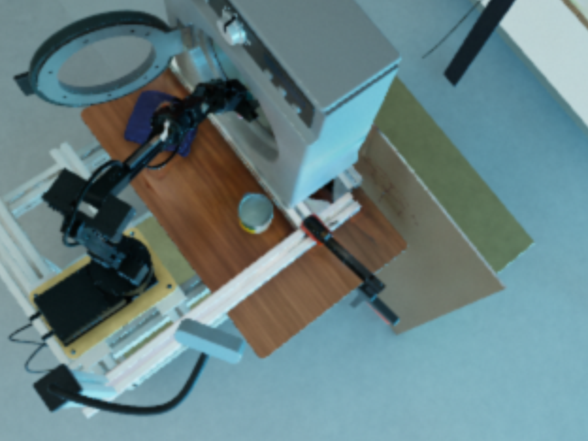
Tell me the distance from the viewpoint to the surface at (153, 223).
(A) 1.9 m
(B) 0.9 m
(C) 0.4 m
A

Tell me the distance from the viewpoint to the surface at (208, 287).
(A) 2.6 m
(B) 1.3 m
B

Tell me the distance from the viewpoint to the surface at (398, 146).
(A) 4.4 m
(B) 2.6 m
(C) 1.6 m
C

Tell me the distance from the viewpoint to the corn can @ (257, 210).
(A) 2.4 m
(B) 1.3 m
B

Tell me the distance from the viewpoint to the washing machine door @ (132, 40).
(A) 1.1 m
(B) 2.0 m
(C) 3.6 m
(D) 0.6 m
A

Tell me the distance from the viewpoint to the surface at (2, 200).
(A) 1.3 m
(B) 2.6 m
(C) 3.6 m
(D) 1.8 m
A

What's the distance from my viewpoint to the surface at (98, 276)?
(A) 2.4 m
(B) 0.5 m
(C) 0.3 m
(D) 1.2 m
D

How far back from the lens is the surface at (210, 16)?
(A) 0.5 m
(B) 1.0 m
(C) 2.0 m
B

